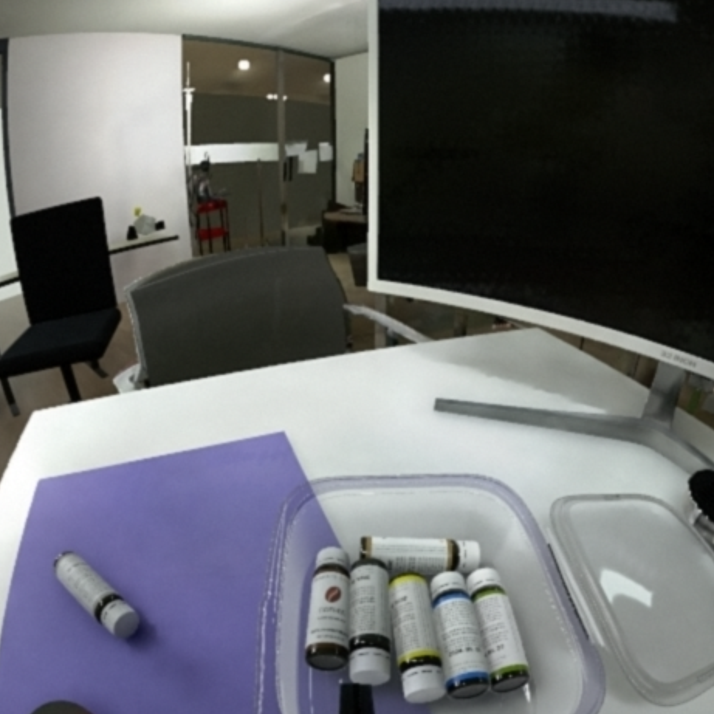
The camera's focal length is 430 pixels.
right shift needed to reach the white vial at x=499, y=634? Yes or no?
yes
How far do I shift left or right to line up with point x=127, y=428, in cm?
left: 24.5
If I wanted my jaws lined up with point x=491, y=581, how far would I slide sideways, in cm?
right: 8.4
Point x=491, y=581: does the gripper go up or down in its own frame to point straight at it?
up
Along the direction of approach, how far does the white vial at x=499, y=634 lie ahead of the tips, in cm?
6.5
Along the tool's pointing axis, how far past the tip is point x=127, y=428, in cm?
28.8
